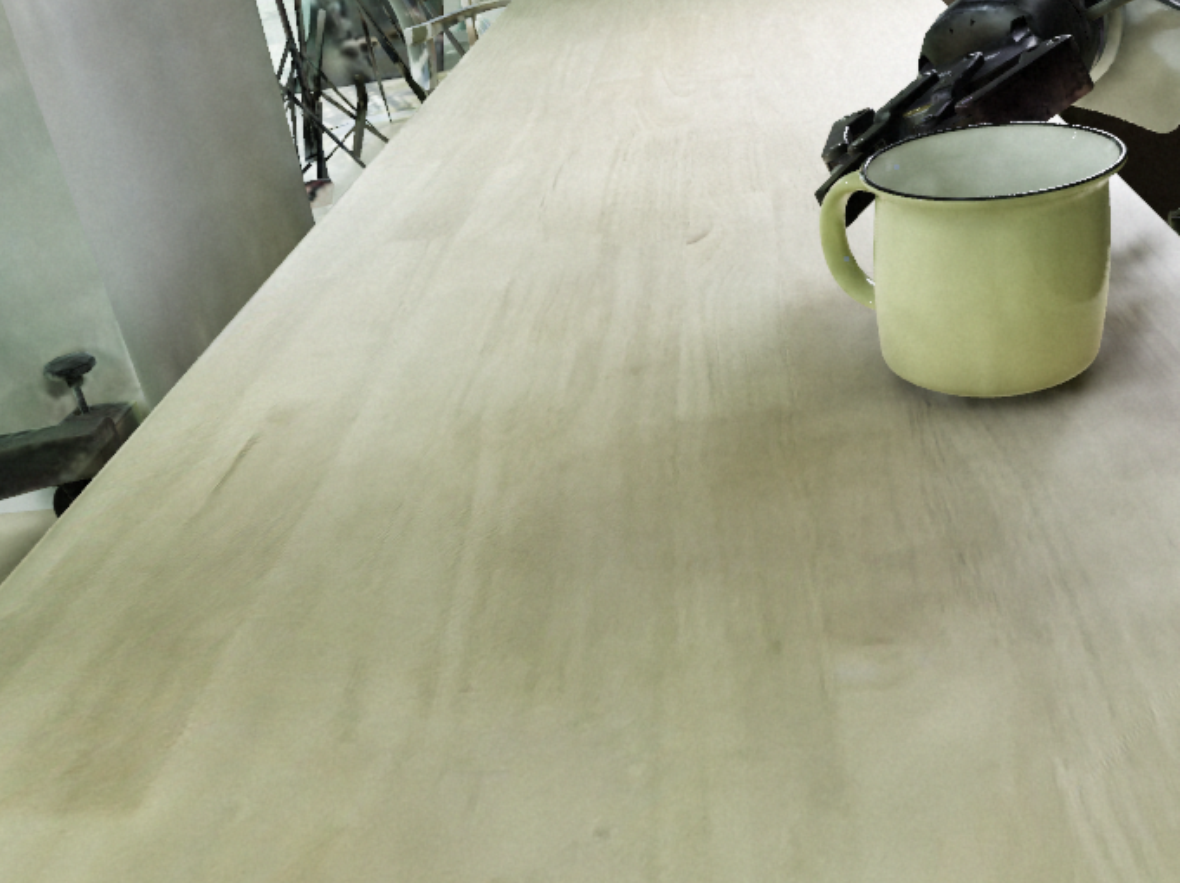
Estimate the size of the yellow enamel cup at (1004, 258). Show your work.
Actual size ≈ 12.0 cm
Edge pixels: (825, 258), (1110, 258)
Apparent size = 1110 - 825 = 285 px
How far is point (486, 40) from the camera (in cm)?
145.2
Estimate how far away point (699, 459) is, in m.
0.469
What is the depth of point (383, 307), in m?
0.687
